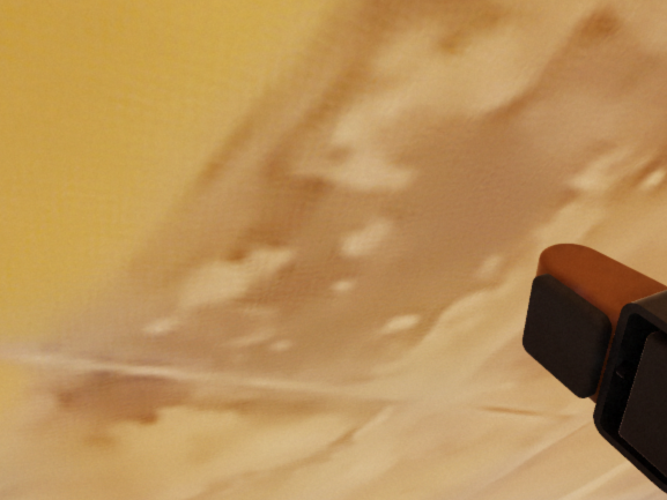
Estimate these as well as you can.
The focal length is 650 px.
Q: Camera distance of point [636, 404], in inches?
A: 5.2 inches, roughly.
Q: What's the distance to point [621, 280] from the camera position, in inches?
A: The depth is 5.6 inches.
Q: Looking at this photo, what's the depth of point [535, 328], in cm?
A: It's 15.2 centimeters away.
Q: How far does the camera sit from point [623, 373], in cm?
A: Around 13.5 centimeters.
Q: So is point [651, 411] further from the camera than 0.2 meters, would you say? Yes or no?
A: no
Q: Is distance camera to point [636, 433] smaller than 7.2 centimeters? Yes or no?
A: no
